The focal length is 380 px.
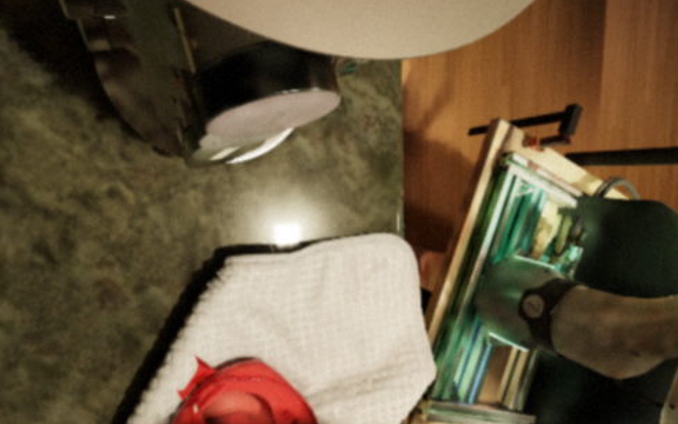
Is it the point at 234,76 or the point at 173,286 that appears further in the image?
the point at 173,286

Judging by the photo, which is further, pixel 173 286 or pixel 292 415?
pixel 292 415

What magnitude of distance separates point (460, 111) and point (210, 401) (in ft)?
5.104

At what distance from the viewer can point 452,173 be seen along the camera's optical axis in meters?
1.661

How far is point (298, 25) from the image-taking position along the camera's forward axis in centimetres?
8.5

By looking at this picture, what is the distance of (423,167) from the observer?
159.9cm

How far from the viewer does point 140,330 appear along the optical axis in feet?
1.255

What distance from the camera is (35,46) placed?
1.097 ft

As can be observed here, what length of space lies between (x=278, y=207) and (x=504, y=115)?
162.0 cm

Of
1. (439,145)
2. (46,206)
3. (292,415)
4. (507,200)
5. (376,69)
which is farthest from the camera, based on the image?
(439,145)

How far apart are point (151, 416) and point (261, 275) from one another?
0.549 ft

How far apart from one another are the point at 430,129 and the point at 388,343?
4.118ft

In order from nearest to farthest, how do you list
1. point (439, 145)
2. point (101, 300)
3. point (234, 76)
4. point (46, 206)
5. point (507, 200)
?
point (234, 76) < point (46, 206) < point (101, 300) < point (507, 200) < point (439, 145)

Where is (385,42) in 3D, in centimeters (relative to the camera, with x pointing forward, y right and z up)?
(9.3, 1.2, 4.1)

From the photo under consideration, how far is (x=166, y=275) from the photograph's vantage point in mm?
388

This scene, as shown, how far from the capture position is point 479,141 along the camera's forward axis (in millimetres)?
1707

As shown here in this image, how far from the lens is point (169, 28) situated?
122 millimetres

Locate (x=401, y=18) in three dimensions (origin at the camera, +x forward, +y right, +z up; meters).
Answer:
(0.093, 0.015, 0.046)

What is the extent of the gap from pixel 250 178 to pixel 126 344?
0.680 ft

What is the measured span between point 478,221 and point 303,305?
40.5 cm

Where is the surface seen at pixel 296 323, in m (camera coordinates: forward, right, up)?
(0.445, -0.049, -0.132)

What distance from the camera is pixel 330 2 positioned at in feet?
0.281

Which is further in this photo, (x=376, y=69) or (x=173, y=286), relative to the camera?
(x=376, y=69)
